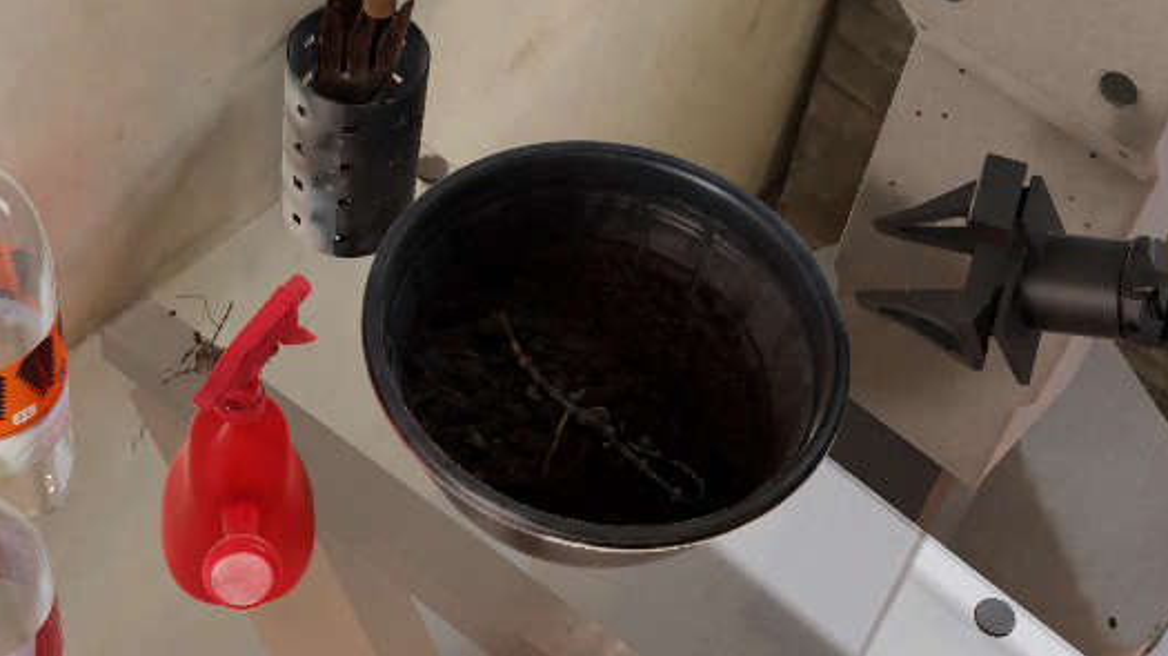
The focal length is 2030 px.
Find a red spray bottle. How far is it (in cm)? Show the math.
Position in the image: (210, 543)
Endpoints: (160, 524), (310, 489)
Size in pixels = √((310 − 160)² + (524 − 489)²) = 154 px
Actual size ≈ 10.2 cm
Depth = focal length × actual size ÷ size in pixels = 2030 × 10.2 ÷ 154 = 134.5 cm
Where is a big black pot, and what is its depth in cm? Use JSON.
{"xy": [735, 354], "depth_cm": 144.0}
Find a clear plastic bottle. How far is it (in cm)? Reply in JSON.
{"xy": [3, 352], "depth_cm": 118.9}
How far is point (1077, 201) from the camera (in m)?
1.353
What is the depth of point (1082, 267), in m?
1.124
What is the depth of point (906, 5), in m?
1.286
